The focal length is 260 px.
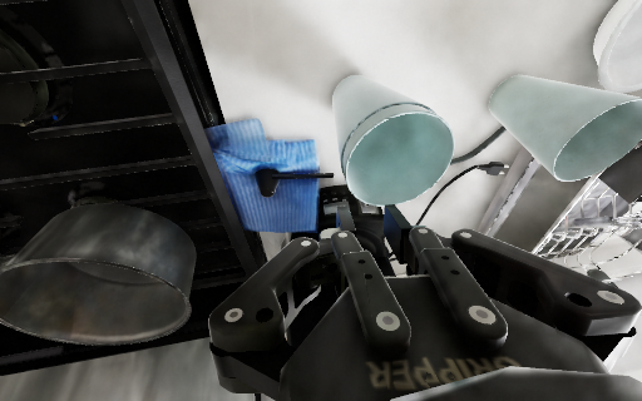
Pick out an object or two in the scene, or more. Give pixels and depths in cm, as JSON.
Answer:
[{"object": "black scoop", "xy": [263, 176], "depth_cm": 33.9}, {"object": "silver saucepan", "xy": [83, 295], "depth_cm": 36.0}, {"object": "pale teal cup", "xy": [410, 135], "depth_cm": 25.0}, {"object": "power cord", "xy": [497, 169], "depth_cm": 41.0}, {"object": "stove grate", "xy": [182, 99], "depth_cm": 24.6}]

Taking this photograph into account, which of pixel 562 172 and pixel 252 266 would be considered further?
pixel 252 266

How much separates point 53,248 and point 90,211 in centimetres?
5.5

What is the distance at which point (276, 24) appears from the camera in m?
0.25

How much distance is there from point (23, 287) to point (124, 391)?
0.20 m

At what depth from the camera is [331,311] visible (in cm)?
8.0

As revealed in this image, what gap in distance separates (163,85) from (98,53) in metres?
0.11

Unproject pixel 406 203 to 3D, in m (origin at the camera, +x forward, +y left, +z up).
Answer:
(0.449, -0.150, -0.005)

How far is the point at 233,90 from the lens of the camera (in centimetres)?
28.3

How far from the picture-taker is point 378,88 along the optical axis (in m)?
0.23

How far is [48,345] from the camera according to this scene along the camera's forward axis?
0.43 m

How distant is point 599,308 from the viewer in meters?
0.07

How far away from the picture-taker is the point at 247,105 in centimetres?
29.6

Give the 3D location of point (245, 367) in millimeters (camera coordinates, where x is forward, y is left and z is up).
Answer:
(72, 21, -47)

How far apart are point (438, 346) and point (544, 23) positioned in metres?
0.39

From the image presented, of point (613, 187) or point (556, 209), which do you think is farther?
point (556, 209)

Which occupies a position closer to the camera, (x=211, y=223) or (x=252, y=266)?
(x=211, y=223)

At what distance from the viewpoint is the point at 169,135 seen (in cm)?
33.5
